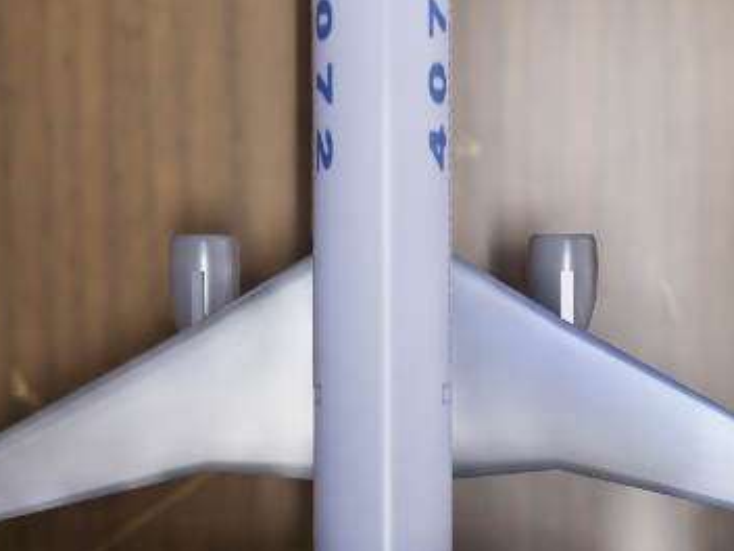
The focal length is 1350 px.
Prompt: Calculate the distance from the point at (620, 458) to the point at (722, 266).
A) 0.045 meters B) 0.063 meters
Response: A

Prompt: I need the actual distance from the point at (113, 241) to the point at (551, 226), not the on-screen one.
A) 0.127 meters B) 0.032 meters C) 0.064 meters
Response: C

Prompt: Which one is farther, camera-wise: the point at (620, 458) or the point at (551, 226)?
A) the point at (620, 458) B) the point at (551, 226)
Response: B

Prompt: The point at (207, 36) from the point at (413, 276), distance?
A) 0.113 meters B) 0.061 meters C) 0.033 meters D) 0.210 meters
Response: B

